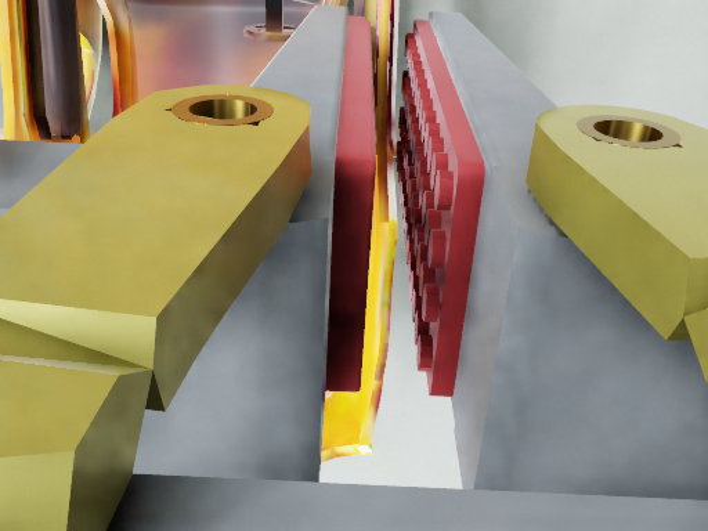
Between pixel (557,0) and pixel (262,194), the lens is nearest to pixel (262,194).
The camera is separated from pixel (315,389) by 4.9 cm.
The depth of pixel (14,91) is 9.5 cm.
Measured point to point, pixel (427,57) and pixel (315,389) are 4.8 cm apart.
Between pixel (69,148) and pixel (427,57), the object deeper in the scene is pixel (427,57).
